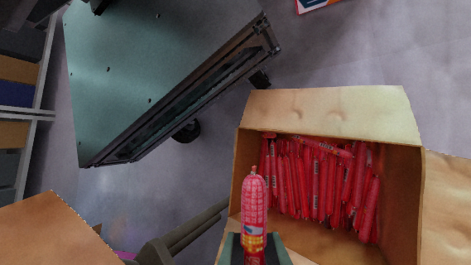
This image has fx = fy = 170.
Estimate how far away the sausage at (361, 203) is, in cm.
37.2
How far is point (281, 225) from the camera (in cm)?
36.8
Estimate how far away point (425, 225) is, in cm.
21.7
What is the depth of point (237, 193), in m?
0.36
